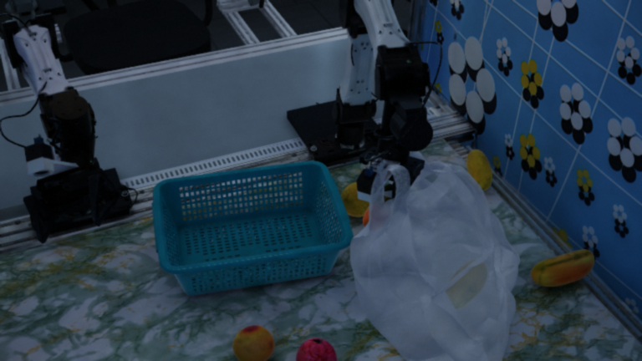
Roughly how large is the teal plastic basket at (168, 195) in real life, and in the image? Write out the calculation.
True size ≈ 35.8 cm
Opposite edges: (155, 241), (346, 211)
Size in pixels = sqrt((346 - 155)^2 + (241 - 211)^2) = 193 px
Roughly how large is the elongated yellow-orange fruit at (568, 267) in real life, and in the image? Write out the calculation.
True size ≈ 12.4 cm
Opposite edges: (532, 278), (594, 260)
Size in pixels = sqrt((594 - 532)^2 + (278 - 260)^2) = 65 px
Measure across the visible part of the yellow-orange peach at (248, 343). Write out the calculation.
True size ≈ 7.0 cm
Opposite edges: (233, 343), (275, 343)
Size in pixels = 275 - 233 = 42 px
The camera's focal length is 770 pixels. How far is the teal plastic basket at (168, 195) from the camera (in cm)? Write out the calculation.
Depth = focal length * true size / size in pixels = 770 * 35.8 / 193 = 142.8 cm
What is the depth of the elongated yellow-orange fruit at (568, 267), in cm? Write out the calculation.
Depth = focal length * true size / size in pixels = 770 * 12.4 / 65 = 146.9 cm
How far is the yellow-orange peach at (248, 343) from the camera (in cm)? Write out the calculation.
Depth = focal length * true size / size in pixels = 770 * 7.0 / 42 = 128.3 cm
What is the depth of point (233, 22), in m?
2.30
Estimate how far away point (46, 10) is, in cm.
246.6
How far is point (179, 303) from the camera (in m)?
1.43
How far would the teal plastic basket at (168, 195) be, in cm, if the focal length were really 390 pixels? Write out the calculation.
Depth = focal length * true size / size in pixels = 390 * 35.8 / 193 = 72.3 cm
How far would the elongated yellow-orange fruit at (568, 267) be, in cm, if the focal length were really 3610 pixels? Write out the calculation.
Depth = focal length * true size / size in pixels = 3610 * 12.4 / 65 = 688.7 cm
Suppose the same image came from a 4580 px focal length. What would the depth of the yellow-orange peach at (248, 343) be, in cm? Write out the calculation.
Depth = focal length * true size / size in pixels = 4580 * 7.0 / 42 = 763.3 cm
